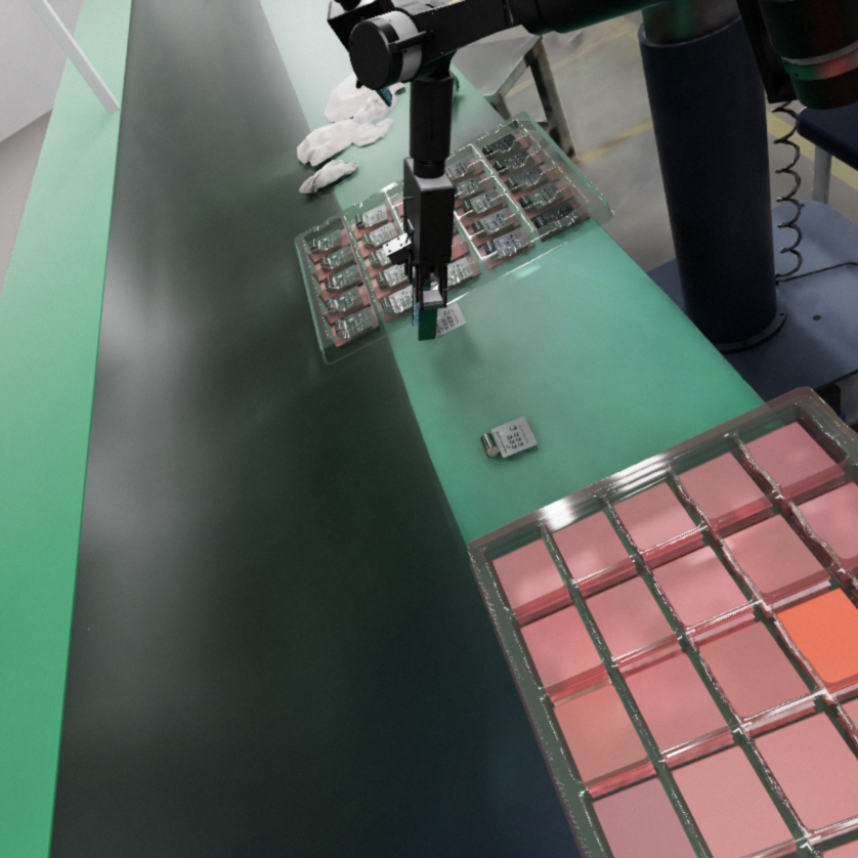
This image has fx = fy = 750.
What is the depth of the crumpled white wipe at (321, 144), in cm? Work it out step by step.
Actual span: about 14.1 cm
Opposite edges: (300, 160), (353, 122)
Apparent span = sqrt((353 - 300)^2 + (160 - 122)^2) = 65 px
Depth = focal length * actual span / apparent span = 750 * 14.1 / 65 = 162.7 cm
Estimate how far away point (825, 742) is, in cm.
55.4
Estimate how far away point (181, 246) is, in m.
1.64
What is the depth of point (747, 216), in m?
1.20
